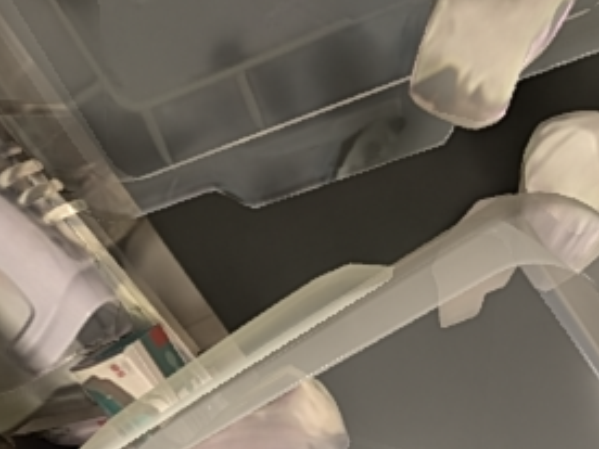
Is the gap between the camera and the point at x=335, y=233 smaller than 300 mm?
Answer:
Yes
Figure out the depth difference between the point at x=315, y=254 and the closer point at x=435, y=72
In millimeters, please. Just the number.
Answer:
74
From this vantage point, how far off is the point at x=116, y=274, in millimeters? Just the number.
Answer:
704
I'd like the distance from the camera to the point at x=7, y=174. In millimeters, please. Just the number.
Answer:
642
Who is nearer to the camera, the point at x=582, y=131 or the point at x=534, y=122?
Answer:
point at x=582, y=131
